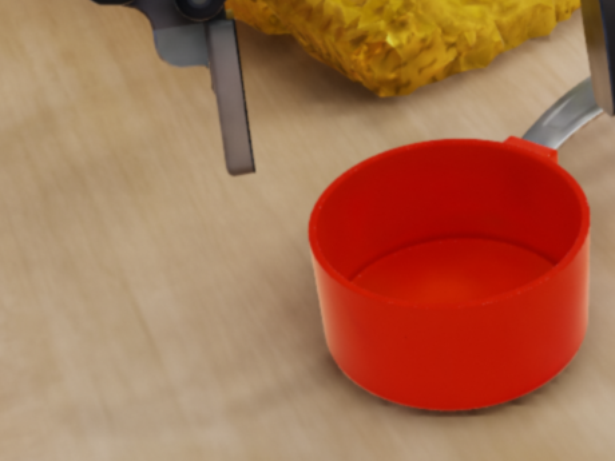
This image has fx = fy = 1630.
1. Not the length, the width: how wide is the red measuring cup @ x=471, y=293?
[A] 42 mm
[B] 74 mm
B
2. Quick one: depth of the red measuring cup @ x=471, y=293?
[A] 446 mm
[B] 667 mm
A
